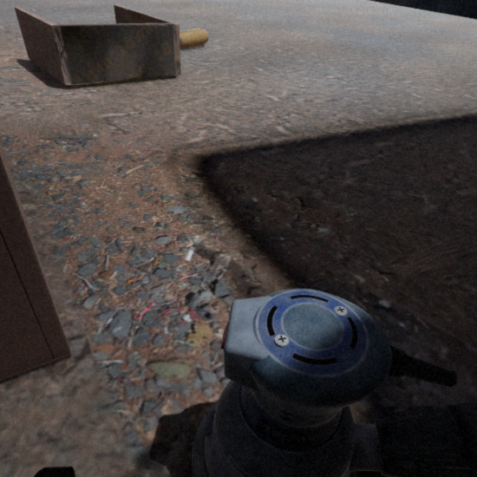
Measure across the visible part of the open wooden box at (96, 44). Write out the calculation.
Real span ≈ 43.7 cm
Edge pixels: (26, 46), (179, 42)
Span in pixels = √((179 - 26)² + (46 - 42)²) = 153 px
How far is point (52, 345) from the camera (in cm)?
31.1
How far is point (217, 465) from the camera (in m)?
0.23
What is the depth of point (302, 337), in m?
0.17
